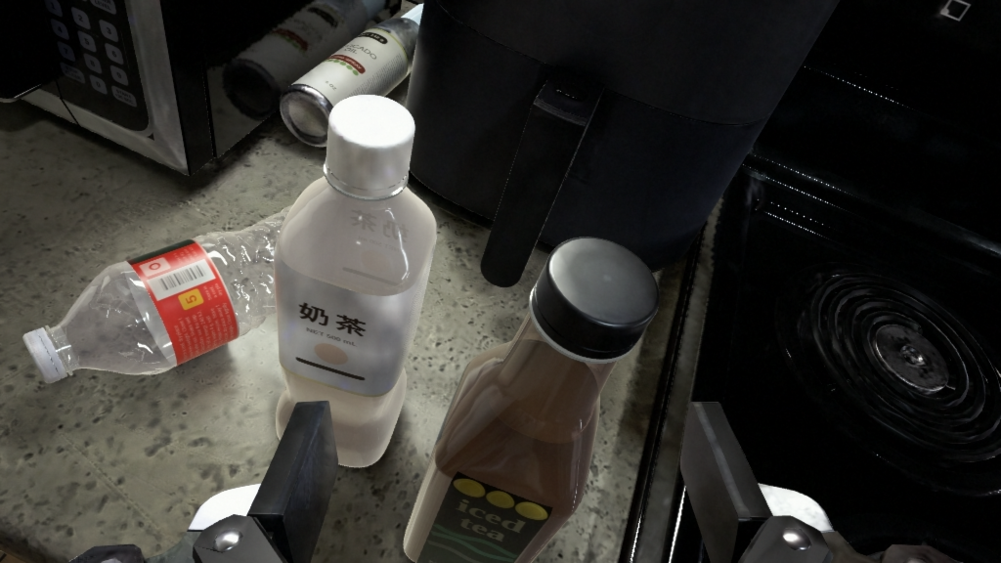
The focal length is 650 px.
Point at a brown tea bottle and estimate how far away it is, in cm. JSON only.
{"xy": [521, 425], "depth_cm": 23.6}
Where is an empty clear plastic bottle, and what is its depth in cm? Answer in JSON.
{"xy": [214, 301], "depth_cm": 35.4}
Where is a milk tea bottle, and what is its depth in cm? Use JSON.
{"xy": [352, 351], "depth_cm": 28.1}
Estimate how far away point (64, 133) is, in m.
0.478
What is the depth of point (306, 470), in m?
0.135
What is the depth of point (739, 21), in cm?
35.2
